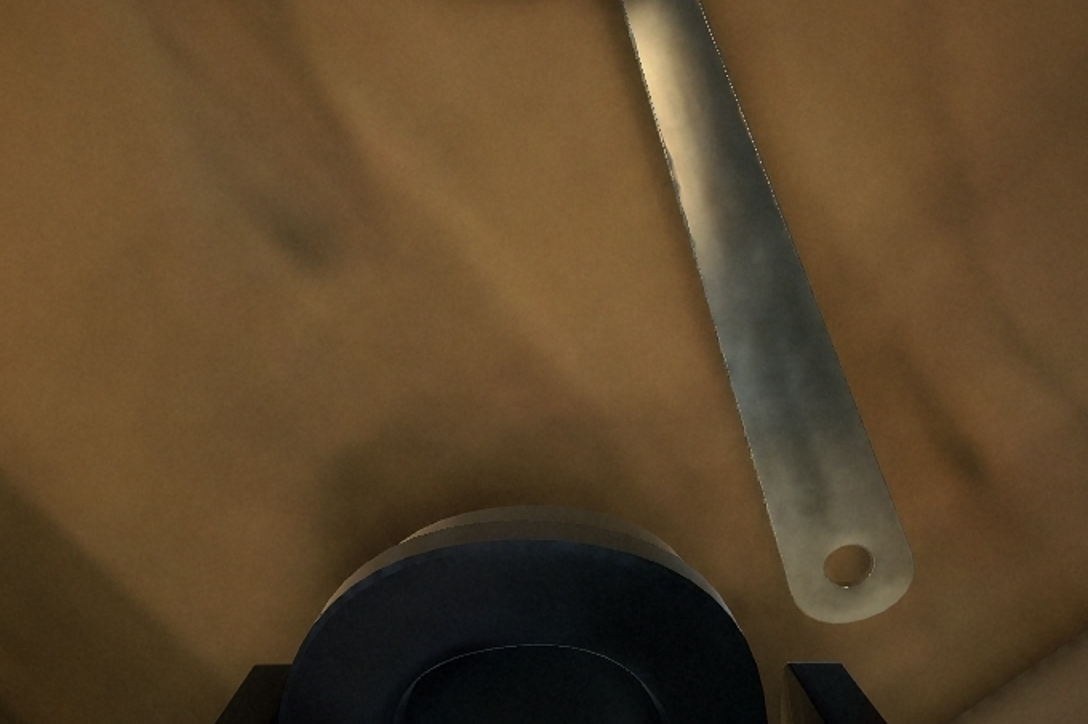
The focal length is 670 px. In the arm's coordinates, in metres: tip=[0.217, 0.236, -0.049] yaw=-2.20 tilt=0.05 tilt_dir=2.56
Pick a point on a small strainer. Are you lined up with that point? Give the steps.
Small strainer: at (839, 472)
Spot straight below the gripper: (546, 634)
Offset right in the picture ≈ 0.043 m
Offset up in the picture ≈ 0.029 m
Picture right, in the arm's axes = (cos(yaw), sin(yaw)) = (cos(-2.20), sin(-2.20)) = (-0.589, -0.808)
Picture up, in the arm's axes = (-sin(yaw), cos(yaw)) = (0.808, -0.589)
Move = offset right × picture right + offset up × picture up = 0.043 × (-0.589, -0.808) + 0.029 × (0.808, -0.589) = (-0.002, -0.052) m
Goal = tip + move = (0.217, 0.236) + (-0.002, -0.052) = (0.215, 0.184) m
Length of the move = √((-0.002)² + (-0.052)²) = 0.052 m
Lined up (within 0.02 m)? 0.052 ≥ 0.02, so no
